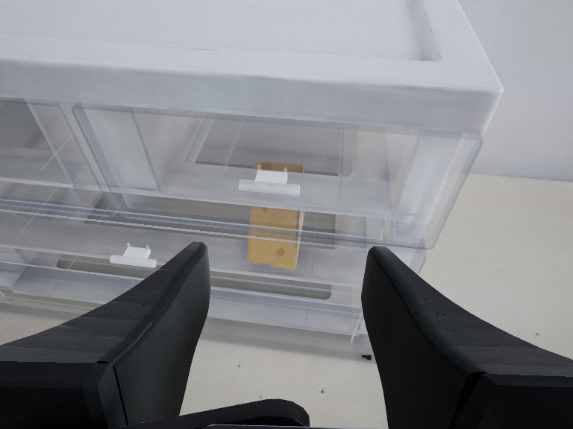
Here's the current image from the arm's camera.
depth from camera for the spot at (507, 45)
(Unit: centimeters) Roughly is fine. around 35 centimetres
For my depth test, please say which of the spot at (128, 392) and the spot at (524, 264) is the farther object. the spot at (524, 264)
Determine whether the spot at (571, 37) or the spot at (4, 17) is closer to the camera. the spot at (4, 17)
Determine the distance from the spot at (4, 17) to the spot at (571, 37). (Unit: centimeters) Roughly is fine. around 43 centimetres
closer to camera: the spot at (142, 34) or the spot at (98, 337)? the spot at (98, 337)
